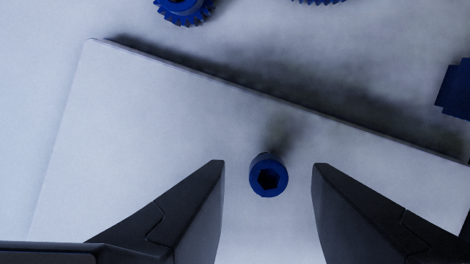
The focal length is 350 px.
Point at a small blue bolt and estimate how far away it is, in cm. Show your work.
Position in the image: (271, 178)
Endpoints: (248, 175), (288, 175)
Apparent size = 288 - 248 = 40 px
True size ≈ 1.3 cm
Distance = focal length · true size / apparent size = 350 · 1.3 / 40 = 11.4 cm
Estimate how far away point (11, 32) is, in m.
0.135
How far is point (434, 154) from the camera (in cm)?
12.4
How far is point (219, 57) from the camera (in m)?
0.134
